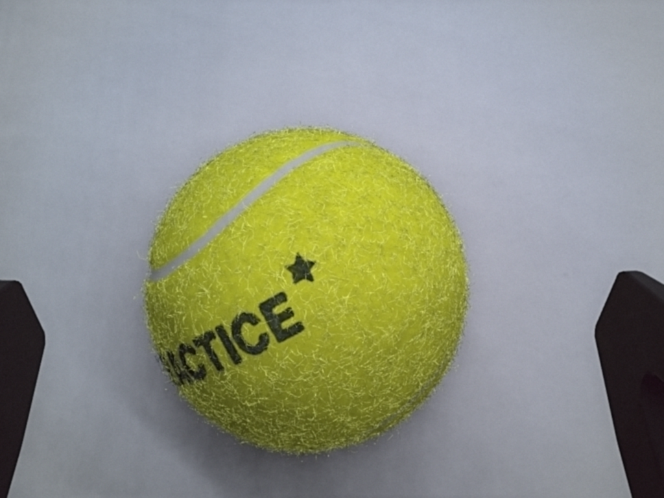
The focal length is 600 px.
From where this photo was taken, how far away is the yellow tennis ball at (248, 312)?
9.5cm
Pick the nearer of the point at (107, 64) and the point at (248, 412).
the point at (248, 412)
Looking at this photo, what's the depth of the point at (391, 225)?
10.1cm
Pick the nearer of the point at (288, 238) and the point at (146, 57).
the point at (288, 238)
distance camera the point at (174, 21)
18.9cm
